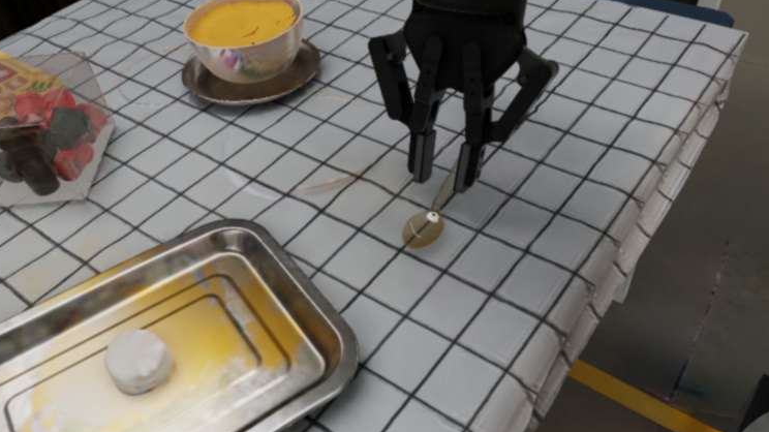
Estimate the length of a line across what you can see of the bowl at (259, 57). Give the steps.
True size ≈ 10.6 cm
Edge pixels: (189, 45), (302, 28)
Apparent size = √((302 − 189)² + (45 − 28)²) = 114 px
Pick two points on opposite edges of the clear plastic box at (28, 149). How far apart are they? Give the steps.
True size ≈ 13.0 cm
Edge pixels: (20, 57), (33, 203)
Apparent size = √((33 − 20)² + (203 − 57)²) = 147 px
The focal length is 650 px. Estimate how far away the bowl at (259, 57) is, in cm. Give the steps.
Distance from the camera = focal length × true size ÷ apparent size = 650 × 10.6 ÷ 114 = 60.4 cm
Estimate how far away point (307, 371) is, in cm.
40.6
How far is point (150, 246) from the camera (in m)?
0.498
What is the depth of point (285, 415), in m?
0.366
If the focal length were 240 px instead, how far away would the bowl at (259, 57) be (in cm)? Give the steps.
Distance from the camera = focal length × true size ÷ apparent size = 240 × 10.6 ÷ 114 = 22.3 cm
